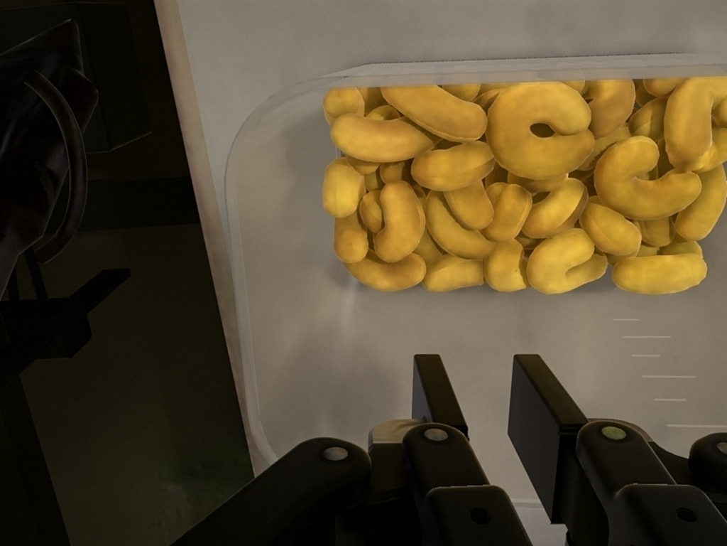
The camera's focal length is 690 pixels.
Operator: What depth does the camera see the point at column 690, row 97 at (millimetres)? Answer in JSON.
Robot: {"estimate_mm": 225}
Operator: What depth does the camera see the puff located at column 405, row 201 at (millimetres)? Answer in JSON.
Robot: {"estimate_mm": 249}
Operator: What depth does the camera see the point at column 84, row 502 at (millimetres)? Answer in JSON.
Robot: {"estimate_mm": 1344}
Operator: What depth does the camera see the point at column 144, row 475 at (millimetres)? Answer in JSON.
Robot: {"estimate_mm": 1308}
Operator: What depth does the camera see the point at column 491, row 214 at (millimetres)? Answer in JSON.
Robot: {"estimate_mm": 252}
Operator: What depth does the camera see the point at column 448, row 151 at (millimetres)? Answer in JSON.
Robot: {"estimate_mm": 233}
